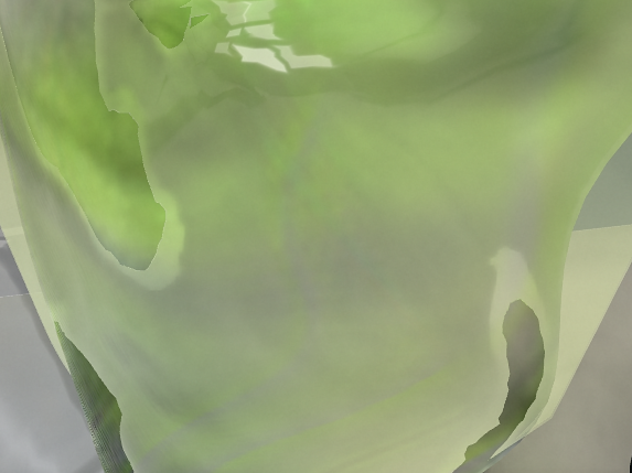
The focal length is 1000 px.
displacement to pixel (462, 466), fingertip origin, gripper axes
Answer in centimetres. A rough figure will do. Reply in plain English.
Travel 2 centimetres right, 1 centimetre down and 1 centimetre forward.
Sideways, where's pixel (103, 436) compared to the fingertips in centimetres? A rough figure will do. Reply in plain English.
3 centimetres left, roughly.
How much distance separates the camera from pixel (103, 436) in centimetres? A rough figure will do. Reply in plain English.
Looks like 14 centimetres.
